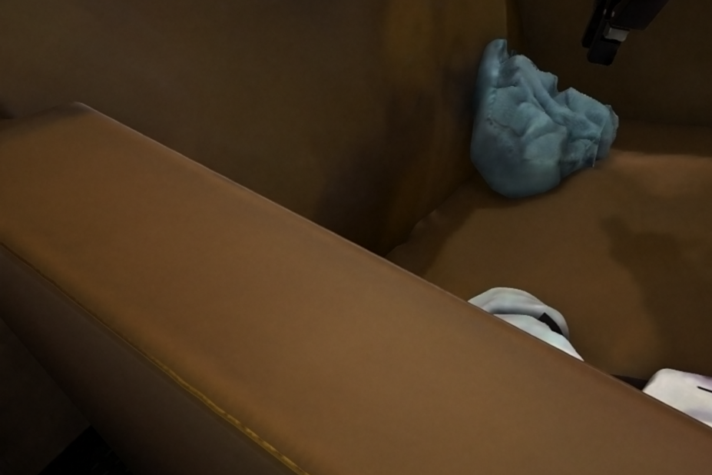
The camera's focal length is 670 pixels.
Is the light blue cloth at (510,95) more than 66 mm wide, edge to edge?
Yes
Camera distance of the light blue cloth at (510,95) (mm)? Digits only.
652
